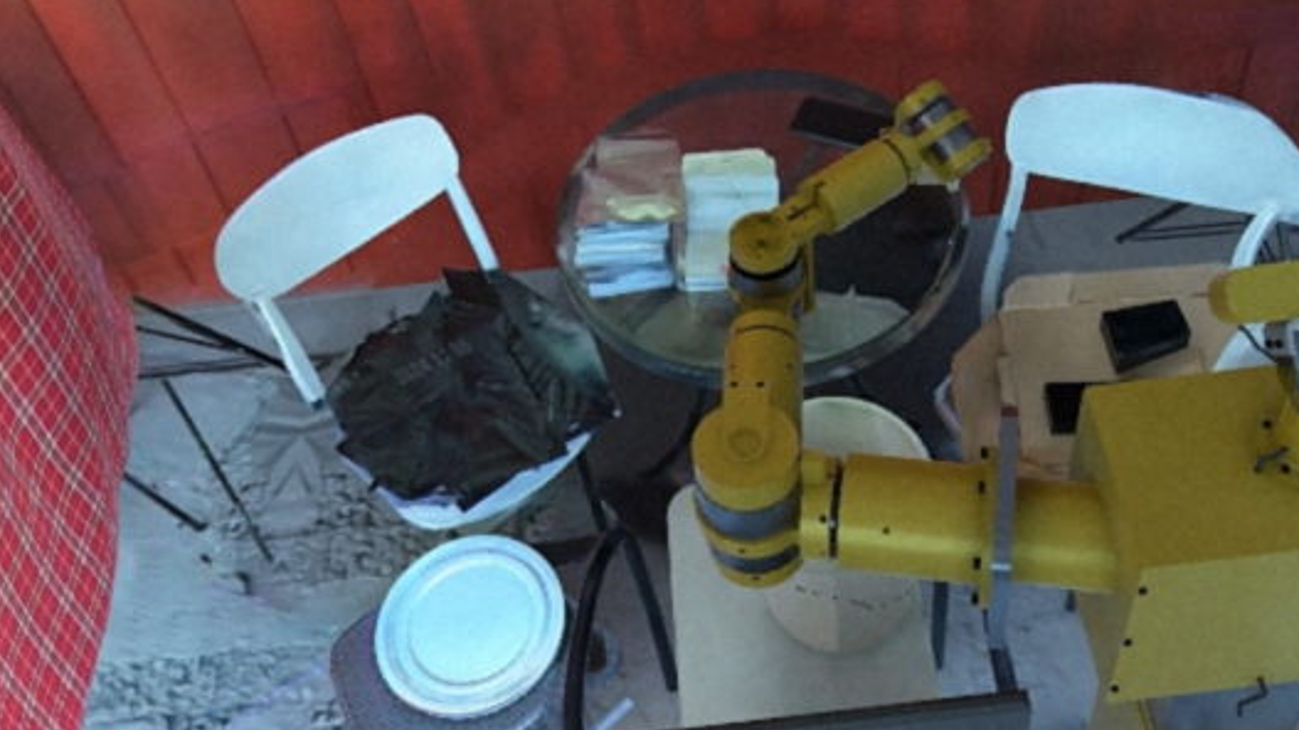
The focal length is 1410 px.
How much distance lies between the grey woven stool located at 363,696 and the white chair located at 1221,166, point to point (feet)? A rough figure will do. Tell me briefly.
It's about 5 feet.
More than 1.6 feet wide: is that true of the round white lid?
no
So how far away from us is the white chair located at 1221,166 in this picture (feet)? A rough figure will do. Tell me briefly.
7 feet, roughly.
